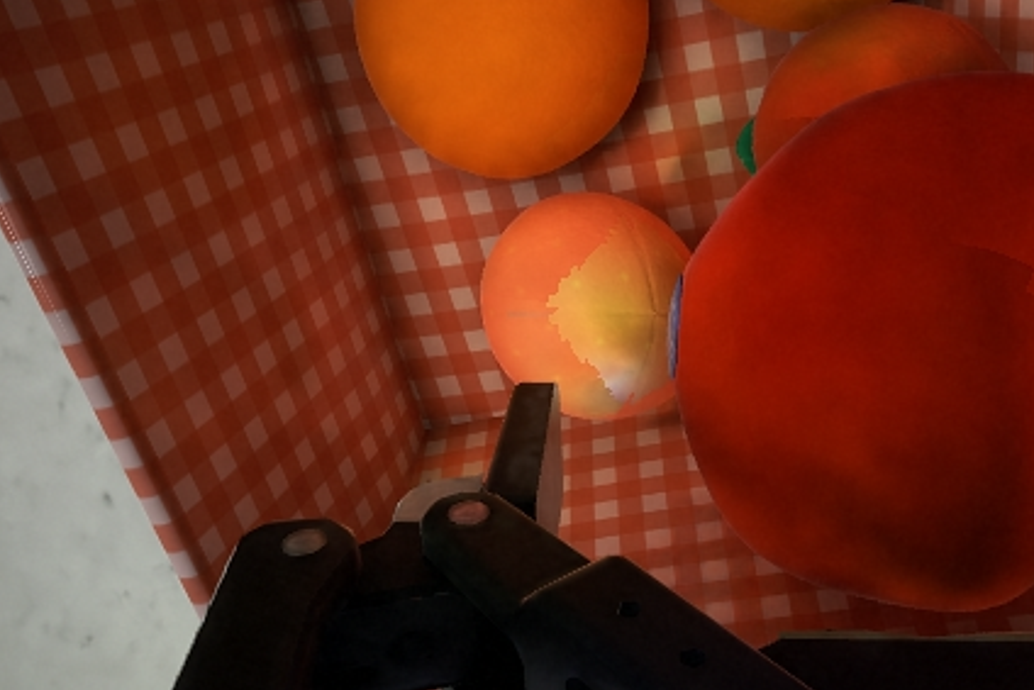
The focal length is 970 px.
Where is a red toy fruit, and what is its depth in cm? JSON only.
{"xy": [964, 247], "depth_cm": 11.8}
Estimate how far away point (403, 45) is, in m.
0.175
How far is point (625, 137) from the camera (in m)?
0.208
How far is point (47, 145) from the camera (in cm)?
13.8
